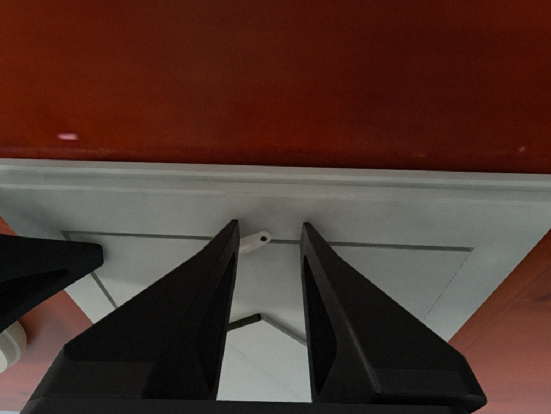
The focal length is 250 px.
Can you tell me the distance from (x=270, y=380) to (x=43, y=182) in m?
0.234

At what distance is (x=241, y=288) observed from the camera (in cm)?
14.9

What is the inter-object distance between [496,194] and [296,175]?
0.272 ft

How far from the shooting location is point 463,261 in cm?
12.5

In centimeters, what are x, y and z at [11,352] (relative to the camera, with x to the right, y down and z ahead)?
(-24.5, 13.4, 23.5)

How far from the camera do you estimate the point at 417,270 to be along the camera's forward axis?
0.429 feet

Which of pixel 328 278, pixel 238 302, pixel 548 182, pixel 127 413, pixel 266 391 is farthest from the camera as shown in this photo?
pixel 266 391

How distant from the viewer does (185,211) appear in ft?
0.375

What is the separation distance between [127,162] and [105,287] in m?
0.089

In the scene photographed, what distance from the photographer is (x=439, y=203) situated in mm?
104

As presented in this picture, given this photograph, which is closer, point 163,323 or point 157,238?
point 163,323

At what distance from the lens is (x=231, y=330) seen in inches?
6.68

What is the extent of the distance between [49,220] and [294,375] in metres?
0.204

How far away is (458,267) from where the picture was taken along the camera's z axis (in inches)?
5.03

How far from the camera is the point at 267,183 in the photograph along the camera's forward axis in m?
0.110

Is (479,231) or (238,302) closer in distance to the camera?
(479,231)

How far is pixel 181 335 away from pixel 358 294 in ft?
0.136

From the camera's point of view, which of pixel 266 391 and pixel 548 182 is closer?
pixel 548 182

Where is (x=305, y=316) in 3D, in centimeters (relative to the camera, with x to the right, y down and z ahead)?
(1.2, 4.5, 10.4)

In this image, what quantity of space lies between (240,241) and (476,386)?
9.5 cm

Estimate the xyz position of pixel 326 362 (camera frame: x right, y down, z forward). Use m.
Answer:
(0.018, 0.054, 0.089)

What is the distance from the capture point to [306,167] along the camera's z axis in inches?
4.48

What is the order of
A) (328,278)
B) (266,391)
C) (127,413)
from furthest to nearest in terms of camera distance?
(266,391) > (328,278) > (127,413)
